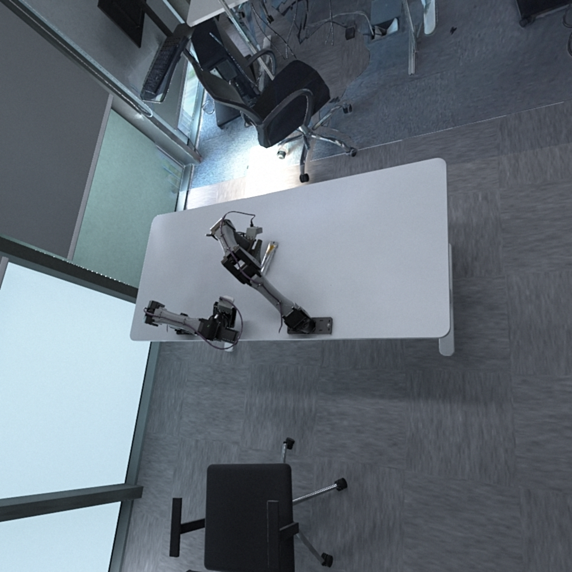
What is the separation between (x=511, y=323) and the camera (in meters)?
2.05

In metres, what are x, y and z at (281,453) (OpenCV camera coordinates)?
(-0.028, 0.973, 2.419)

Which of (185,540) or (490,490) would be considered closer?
(490,490)

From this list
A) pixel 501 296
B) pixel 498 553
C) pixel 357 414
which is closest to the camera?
pixel 498 553

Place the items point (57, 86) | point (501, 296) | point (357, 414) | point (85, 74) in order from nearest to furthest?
1. point (501, 296)
2. point (357, 414)
3. point (57, 86)
4. point (85, 74)

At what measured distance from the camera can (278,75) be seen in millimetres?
2628

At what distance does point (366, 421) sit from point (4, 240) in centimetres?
211.3

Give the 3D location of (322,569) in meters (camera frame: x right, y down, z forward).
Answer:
(0.187, 1.451, 2.128)

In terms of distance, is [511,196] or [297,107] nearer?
[511,196]

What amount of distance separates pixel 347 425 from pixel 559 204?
5.217ft

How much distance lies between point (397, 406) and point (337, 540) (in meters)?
0.75

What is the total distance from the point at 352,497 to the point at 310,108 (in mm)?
2116

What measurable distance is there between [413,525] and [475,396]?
0.69 meters

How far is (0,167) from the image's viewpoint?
84.19 inches

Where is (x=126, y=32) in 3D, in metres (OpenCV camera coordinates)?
(-1.015, -1.616, 2.648)

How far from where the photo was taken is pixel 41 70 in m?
2.36

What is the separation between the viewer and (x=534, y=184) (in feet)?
7.19

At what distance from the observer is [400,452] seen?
2.12 m

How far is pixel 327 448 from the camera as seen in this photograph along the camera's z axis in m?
2.30

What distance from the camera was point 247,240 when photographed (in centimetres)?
178.6

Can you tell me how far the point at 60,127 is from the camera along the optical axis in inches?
96.15

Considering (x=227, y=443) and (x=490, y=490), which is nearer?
(x=490, y=490)

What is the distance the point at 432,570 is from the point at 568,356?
1162 mm
